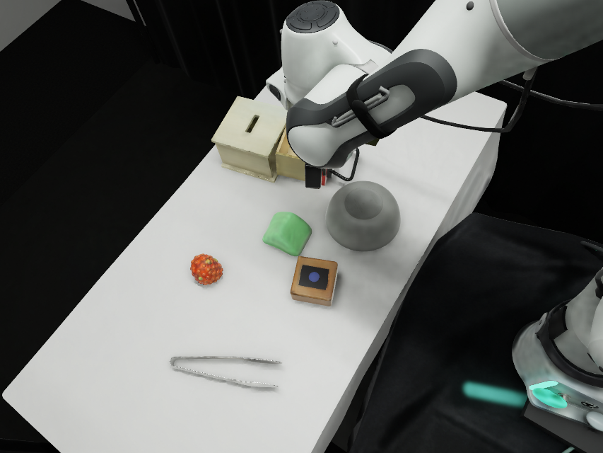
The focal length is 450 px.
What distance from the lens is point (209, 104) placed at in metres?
2.27

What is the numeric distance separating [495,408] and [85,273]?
1.65 meters

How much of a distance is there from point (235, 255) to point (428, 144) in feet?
1.80

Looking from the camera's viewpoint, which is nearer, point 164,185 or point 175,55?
point 164,185

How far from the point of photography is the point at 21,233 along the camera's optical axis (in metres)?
1.99

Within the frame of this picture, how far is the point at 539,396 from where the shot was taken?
762 millimetres

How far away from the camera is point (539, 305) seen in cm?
87.8

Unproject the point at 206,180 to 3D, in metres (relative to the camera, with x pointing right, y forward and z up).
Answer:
(-0.241, 1.138, 0.118)

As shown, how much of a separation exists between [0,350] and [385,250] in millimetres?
1624

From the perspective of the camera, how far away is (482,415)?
0.80m

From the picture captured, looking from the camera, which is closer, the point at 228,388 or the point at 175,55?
the point at 228,388

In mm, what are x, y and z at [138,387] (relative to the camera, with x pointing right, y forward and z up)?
(-332, 908, -328)

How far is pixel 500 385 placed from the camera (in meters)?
0.82

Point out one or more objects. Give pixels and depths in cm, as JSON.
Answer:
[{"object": "brown box", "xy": [322, 276], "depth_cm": 94.8}, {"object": "grey bowl", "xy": [351, 218], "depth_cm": 98.0}, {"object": "soft green block", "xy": [282, 234], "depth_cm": 98.3}]

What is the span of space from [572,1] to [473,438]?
0.69 m

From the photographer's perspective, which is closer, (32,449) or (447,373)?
(447,373)

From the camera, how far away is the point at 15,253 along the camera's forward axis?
1.95 meters

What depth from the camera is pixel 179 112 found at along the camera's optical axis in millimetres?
2259
